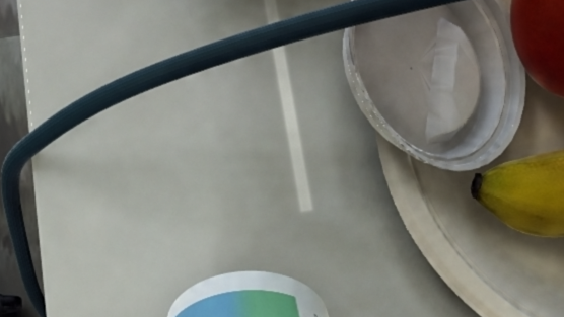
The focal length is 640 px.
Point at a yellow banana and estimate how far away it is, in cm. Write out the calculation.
Location: (529, 203)
Endpoints: (525, 156), (525, 233)
Apparent span = 233 - 156 = 77 px
Real span ≈ 3.2 cm
Depth = focal length * real span / apparent span = 640 * 3.2 / 77 = 26.6 cm
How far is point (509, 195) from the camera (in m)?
0.255
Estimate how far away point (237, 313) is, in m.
0.201
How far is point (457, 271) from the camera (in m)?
0.253
